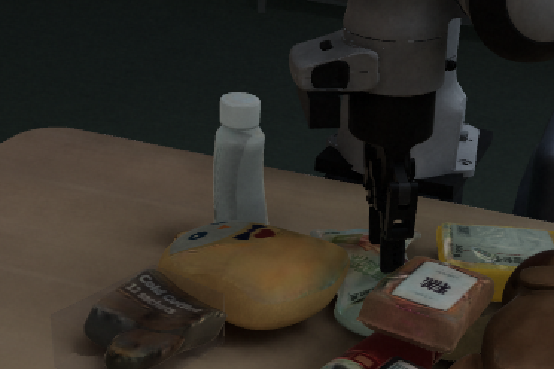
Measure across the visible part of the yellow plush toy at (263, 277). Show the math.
Physical size ≈ 15.7 cm
Edge pixels: (165, 251), (333, 297)
Apparent size = √((333 - 165)² + (297 - 251)²) = 174 px
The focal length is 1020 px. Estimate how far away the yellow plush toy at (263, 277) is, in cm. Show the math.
Depth = focal length × physical size / apparent size = 1020 × 15.7 / 174 = 92.0 cm
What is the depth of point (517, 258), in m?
0.969
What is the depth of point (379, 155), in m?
0.900
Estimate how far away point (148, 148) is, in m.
1.216
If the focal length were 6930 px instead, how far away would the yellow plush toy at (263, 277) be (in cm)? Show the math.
Depth = focal length × physical size / apparent size = 6930 × 15.7 / 174 = 625.3 cm
